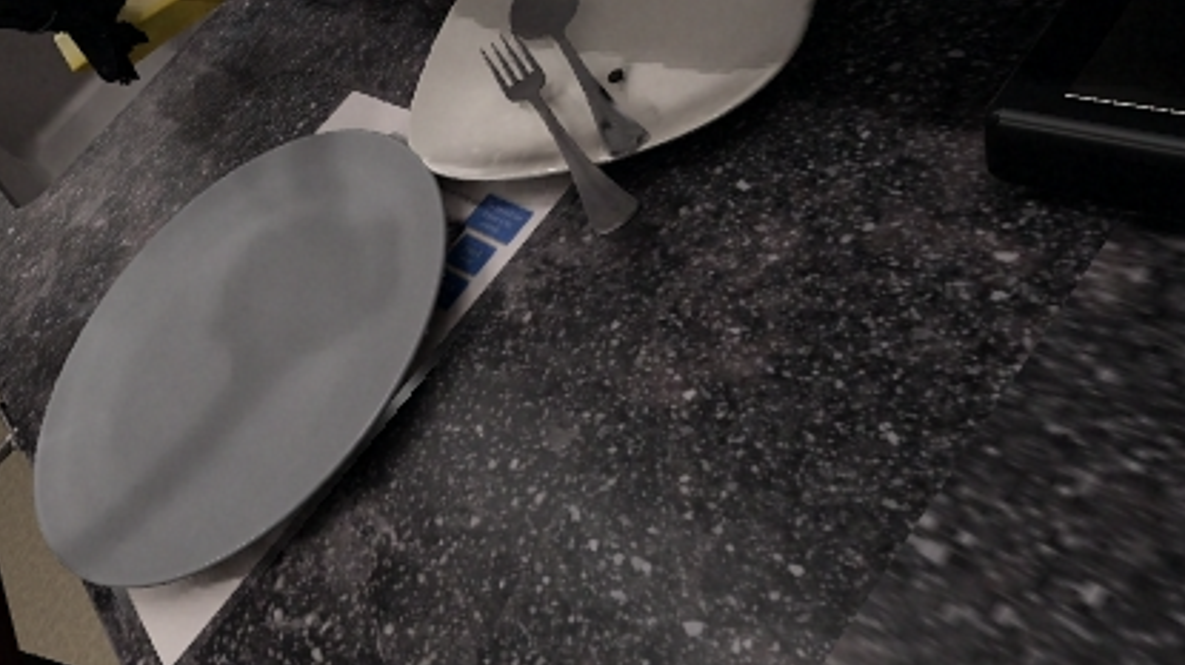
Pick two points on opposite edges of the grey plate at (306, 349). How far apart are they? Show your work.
Physical size ≈ 25.9 cm
Edge pixels: (71, 570), (410, 146)
Size in the image = √((410 - 71)² + (570 - 146)²) = 543 px
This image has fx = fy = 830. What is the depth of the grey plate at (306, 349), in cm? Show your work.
Distance = focal length × physical size / size in the image = 830 × 25.9 / 543 = 39.6 cm
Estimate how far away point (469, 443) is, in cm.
32.7
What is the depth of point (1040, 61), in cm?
25.2
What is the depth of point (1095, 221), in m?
0.252
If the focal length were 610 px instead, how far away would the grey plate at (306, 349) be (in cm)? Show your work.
Distance = focal length × physical size / size in the image = 610 × 25.9 / 543 = 29.1 cm
